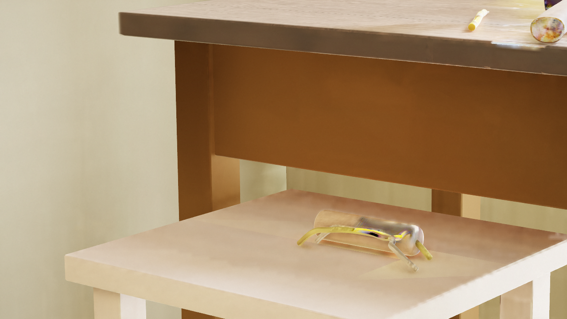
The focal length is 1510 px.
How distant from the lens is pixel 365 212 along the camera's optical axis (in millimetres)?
1721

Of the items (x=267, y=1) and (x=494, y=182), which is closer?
(x=494, y=182)

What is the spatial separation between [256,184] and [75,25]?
0.568m

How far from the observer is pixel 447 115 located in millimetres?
1577

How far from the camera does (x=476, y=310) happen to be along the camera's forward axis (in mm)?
2322

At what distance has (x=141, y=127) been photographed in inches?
101.68

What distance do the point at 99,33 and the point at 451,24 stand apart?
986 millimetres

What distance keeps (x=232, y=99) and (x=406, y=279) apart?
39.9 centimetres

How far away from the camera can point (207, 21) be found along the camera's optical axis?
5.562ft

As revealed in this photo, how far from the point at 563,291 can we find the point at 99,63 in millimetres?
874

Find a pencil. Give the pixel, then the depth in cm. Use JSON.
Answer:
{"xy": [475, 24], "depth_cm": 155.4}

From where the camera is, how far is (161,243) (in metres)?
1.597

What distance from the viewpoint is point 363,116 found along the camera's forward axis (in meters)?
1.645

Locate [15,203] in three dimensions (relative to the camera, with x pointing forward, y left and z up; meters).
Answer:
(2.377, 0.422, -0.069)

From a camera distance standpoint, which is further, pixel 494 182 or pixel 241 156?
pixel 241 156

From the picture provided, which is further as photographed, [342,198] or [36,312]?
[36,312]

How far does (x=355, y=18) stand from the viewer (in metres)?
1.683

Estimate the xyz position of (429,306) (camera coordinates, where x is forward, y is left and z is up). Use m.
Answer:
(1.392, -0.135, -0.136)
